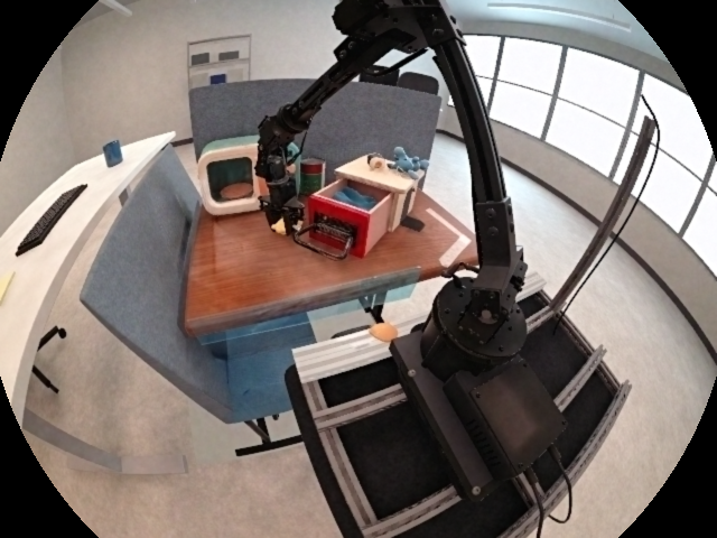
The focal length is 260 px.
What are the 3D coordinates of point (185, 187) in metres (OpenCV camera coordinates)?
(-0.460, -0.216, 0.554)

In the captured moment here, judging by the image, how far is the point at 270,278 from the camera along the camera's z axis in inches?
14.96

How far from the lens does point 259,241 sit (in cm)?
44.6

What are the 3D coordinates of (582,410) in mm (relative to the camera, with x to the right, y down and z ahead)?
(355, 225, 254)

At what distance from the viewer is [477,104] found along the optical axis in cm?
14.2

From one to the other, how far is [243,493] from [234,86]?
1.12m

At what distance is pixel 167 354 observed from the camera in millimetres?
252

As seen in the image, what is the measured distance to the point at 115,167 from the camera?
62.0 cm

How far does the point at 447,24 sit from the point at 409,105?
56.0cm

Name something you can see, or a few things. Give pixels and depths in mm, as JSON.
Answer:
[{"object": "blue plush elephant toy", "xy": [404, 161], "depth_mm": 478}, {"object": "desk mug", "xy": [112, 157], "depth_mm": 608}, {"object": "wooden drawer box", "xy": [361, 170], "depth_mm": 484}, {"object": "computer keyboard", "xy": [75, 195], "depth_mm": 428}]

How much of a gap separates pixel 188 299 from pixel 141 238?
12.1cm

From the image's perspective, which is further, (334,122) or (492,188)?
(334,122)

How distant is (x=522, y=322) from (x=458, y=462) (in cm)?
14.9

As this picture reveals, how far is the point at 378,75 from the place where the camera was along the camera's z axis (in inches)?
6.74

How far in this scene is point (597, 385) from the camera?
28.5cm

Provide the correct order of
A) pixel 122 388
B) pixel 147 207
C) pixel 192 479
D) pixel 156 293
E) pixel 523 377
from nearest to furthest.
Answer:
pixel 523 377
pixel 156 293
pixel 147 207
pixel 192 479
pixel 122 388

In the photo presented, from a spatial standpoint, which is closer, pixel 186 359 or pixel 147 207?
pixel 186 359

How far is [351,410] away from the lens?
0.787 ft
